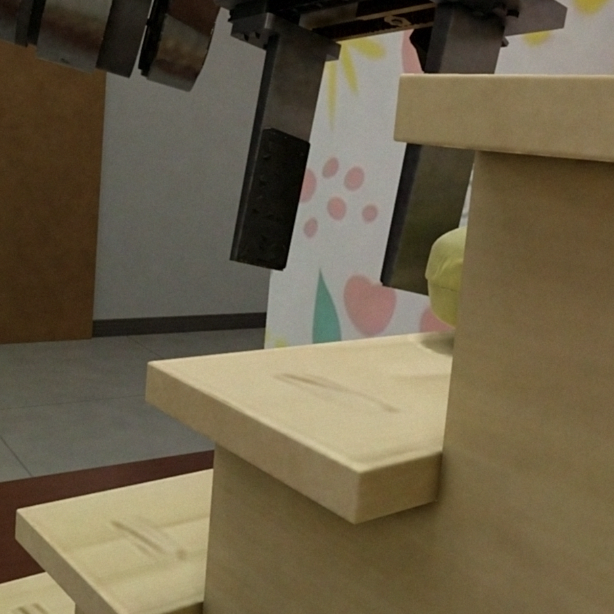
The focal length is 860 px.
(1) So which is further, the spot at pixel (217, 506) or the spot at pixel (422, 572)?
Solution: spot at pixel (217, 506)
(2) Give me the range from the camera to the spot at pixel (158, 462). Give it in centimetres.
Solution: 59
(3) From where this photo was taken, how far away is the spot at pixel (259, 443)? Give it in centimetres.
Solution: 15
